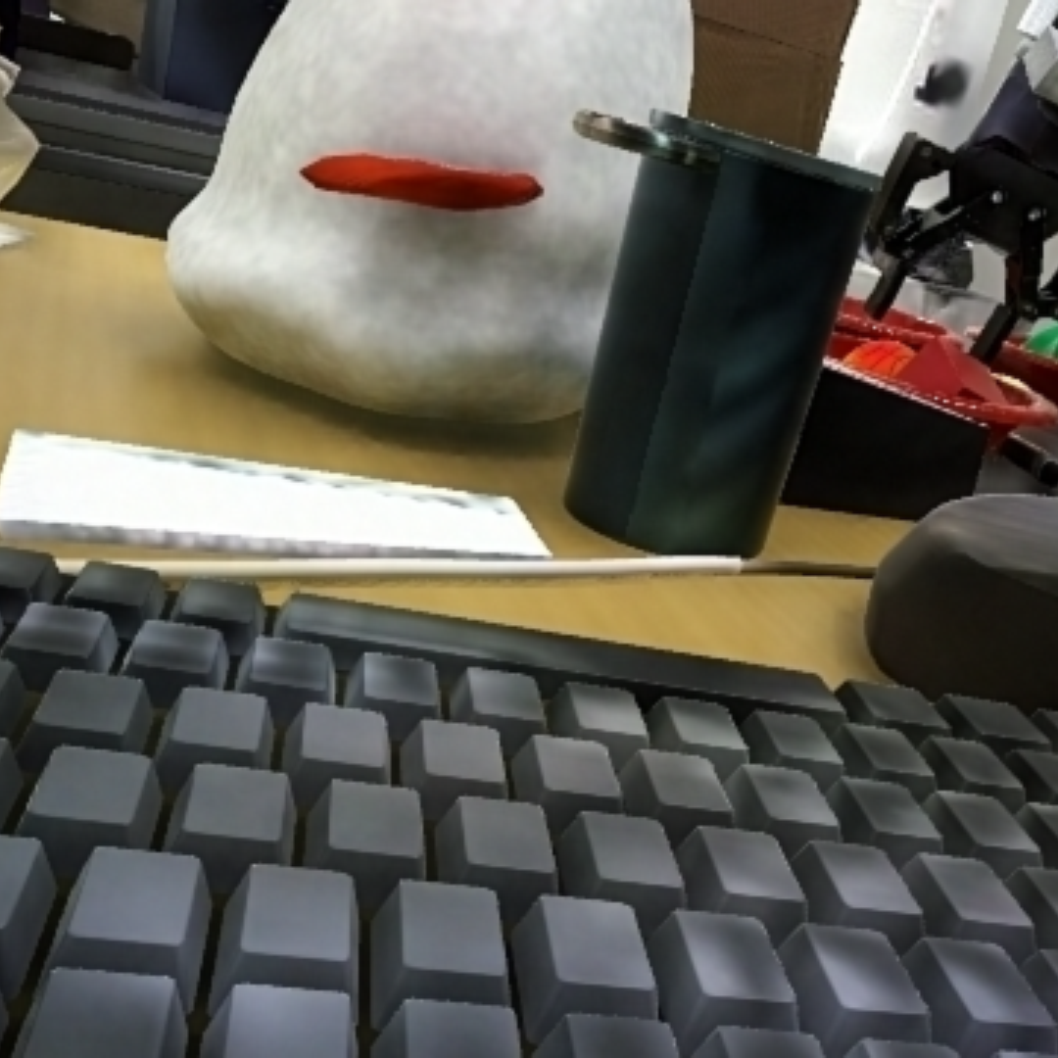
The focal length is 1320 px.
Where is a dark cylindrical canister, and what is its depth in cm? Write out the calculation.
Pixel: (712, 459)
Endpoints: (611, 539), (733, 132)
Apparent size = √((733 − 611)² + (539 − 132)²) = 425 px
Real size ≈ 12.4 cm
Depth = focal length × real size ÷ apparent size = 1320 × 12.4 ÷ 425 = 38.5 cm
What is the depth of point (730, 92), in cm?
148.5
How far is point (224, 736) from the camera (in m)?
0.196
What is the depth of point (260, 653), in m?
0.226
